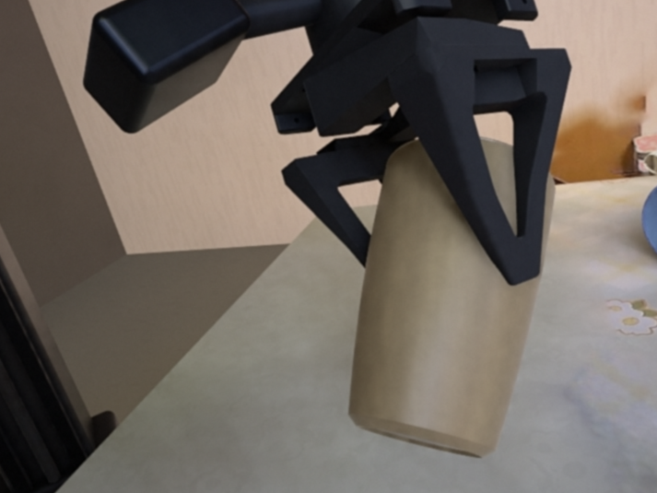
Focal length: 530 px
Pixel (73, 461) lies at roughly 0.717 m from the camera.
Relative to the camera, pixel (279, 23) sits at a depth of 0.187 m.
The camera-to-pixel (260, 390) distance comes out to 0.362 m.
